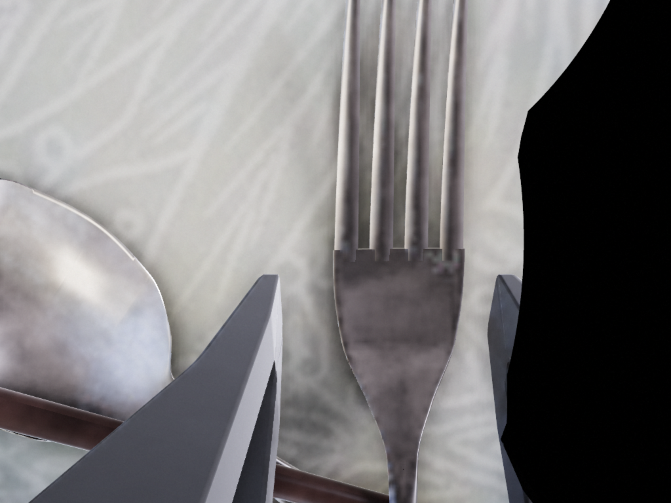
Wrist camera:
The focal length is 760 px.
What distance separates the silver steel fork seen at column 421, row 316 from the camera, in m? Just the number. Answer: 0.142
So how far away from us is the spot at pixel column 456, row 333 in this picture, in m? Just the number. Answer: 0.142
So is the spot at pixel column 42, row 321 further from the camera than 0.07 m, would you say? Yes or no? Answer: yes
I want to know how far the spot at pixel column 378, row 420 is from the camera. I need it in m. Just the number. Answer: 0.139
